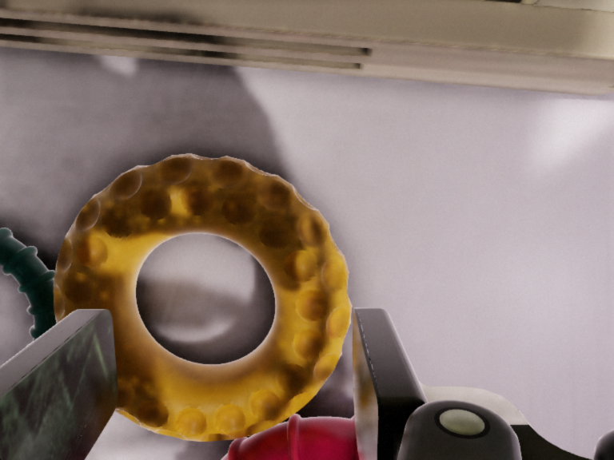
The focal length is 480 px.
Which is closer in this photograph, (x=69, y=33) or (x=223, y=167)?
(x=69, y=33)

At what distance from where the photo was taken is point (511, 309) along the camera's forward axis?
0.511 ft

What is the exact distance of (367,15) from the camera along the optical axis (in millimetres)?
91

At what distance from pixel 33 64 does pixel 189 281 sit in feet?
0.266

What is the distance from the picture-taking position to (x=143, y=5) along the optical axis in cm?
9.2

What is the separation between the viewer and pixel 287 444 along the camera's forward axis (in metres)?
0.145

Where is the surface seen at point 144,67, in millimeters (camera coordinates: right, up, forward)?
(-49, 49, 145)

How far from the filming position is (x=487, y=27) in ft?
0.298

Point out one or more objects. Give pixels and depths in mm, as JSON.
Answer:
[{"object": "thick orange-yellow ring", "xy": [271, 212], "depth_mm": 129}]

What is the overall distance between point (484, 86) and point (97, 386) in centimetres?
12.7

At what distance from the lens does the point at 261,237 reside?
0.131 meters

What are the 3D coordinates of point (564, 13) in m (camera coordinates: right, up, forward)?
(0.048, 0.041, 0.090)

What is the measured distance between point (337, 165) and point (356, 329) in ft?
0.234

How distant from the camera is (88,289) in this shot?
13.6 cm

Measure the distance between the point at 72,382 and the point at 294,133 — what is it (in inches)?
3.69

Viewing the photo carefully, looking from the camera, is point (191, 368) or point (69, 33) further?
point (191, 368)

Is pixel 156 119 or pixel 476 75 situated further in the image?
pixel 156 119

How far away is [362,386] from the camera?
0.240 feet
